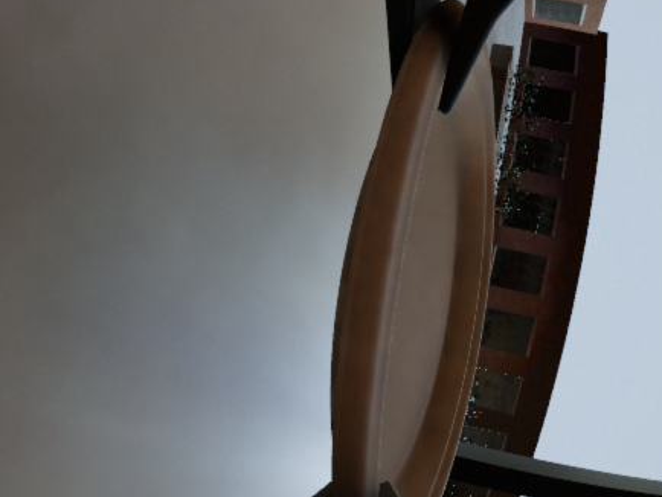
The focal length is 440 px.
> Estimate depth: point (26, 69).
~0.163 metres
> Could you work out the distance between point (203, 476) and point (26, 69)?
~0.348 metres
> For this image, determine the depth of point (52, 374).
~0.207 metres
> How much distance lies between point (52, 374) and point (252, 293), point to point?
~0.209 metres
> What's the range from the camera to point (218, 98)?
~0.300 metres
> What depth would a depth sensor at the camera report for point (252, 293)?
~0.397 metres
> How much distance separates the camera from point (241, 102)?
~0.325 metres
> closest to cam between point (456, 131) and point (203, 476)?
point (456, 131)
